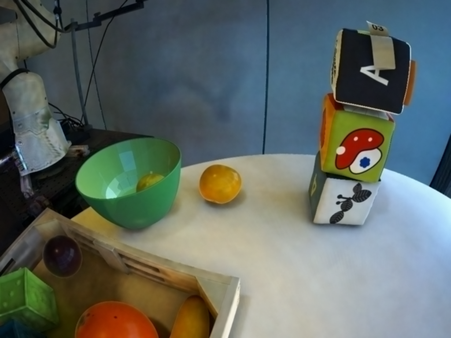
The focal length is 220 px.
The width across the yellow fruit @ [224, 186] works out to 2.3 in.
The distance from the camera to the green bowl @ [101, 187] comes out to 11.8 in.
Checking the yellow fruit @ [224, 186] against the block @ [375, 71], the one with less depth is the block.
